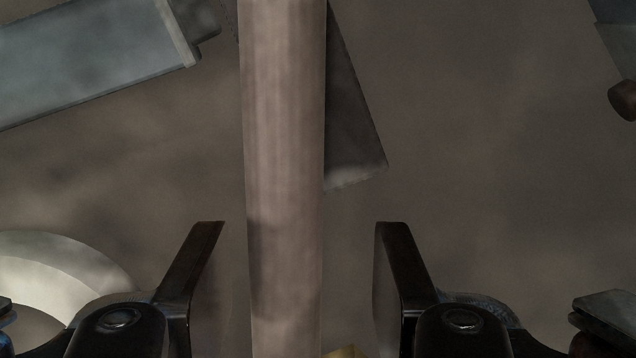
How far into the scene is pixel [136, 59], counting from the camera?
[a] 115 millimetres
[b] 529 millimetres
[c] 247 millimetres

[a]

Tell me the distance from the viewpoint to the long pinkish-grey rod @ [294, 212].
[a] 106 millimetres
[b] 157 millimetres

[a]

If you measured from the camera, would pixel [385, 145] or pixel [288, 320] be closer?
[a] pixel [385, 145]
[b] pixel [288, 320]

[b]

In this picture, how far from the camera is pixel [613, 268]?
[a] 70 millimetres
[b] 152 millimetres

[b]

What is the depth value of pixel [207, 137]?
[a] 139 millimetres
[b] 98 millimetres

[a]

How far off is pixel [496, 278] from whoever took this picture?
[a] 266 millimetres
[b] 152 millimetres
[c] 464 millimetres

[b]

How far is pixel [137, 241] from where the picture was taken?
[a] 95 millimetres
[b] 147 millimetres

[b]

